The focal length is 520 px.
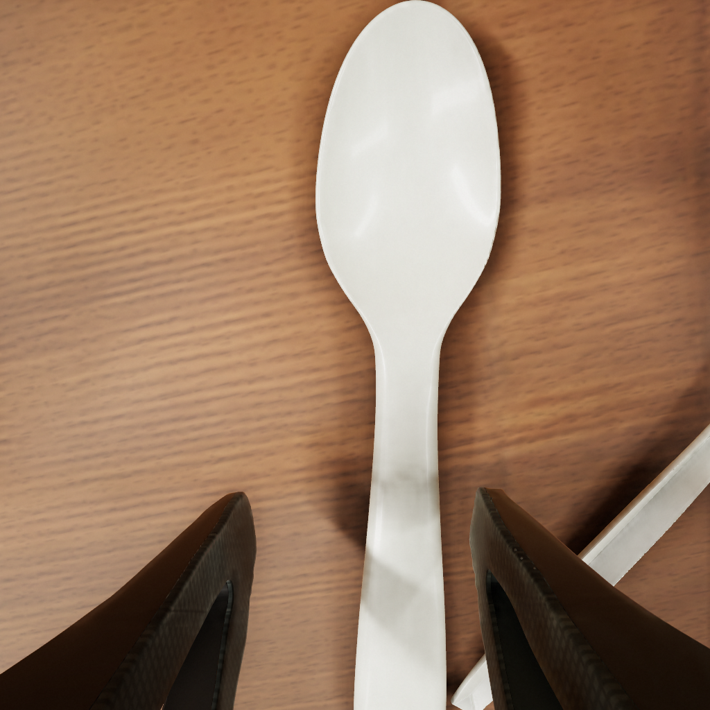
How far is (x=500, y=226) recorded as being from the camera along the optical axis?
4.03 inches

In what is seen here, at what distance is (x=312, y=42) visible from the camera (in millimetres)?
96

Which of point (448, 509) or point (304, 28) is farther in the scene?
point (448, 509)

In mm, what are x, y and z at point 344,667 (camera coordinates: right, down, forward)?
(-3, 77, 129)

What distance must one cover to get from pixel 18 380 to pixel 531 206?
0.371ft

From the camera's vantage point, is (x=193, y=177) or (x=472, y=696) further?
(x=472, y=696)

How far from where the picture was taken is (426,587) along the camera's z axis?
4.35 inches

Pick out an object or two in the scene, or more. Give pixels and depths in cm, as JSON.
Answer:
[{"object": "white spoon", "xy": [397, 102], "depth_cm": 9.1}]

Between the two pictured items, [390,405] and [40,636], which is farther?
[40,636]

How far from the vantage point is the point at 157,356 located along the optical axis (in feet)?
0.364

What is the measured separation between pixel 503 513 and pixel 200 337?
69mm

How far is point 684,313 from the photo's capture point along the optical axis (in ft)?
0.346

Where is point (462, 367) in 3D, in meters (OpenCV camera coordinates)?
(0.022, 0.003, 0.110)

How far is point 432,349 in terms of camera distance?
9.7 centimetres

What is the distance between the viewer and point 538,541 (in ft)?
0.239

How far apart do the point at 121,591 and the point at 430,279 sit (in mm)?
70

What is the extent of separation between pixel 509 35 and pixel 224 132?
2.17 inches

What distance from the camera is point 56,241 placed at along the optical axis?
0.347 feet
